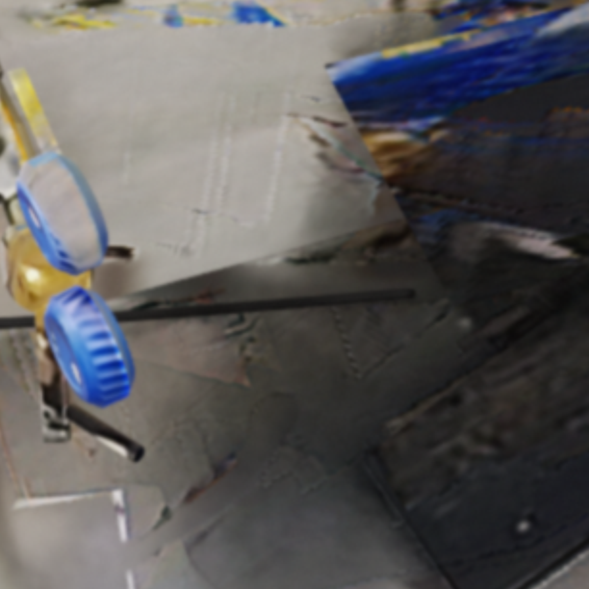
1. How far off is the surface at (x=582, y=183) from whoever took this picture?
1.98 metres
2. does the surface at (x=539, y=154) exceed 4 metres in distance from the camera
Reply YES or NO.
NO
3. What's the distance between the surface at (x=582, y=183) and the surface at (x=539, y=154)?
0.06 metres
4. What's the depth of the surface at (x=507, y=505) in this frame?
2.03 metres
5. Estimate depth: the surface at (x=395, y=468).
2.04 metres
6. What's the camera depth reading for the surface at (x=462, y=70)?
1.81 metres
